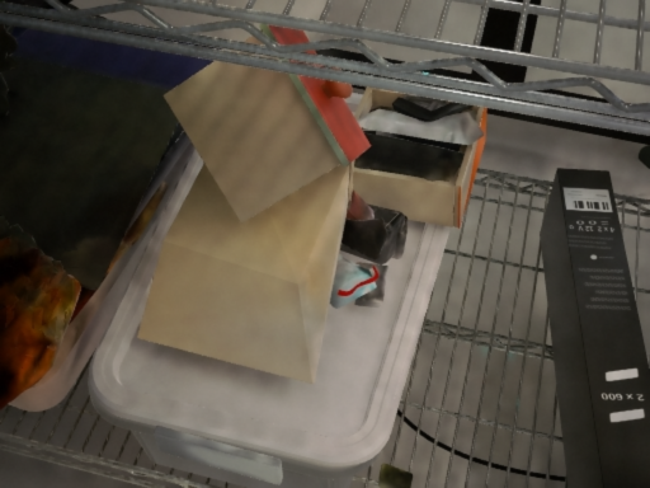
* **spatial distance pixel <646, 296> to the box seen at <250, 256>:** 72 centimeters
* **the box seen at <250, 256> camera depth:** 75 centimeters
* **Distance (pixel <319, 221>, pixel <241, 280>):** 8 centimeters
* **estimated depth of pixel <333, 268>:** 76 centimeters
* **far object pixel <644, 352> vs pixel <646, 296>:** Pixel <646, 296>
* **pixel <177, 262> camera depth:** 78 centimeters
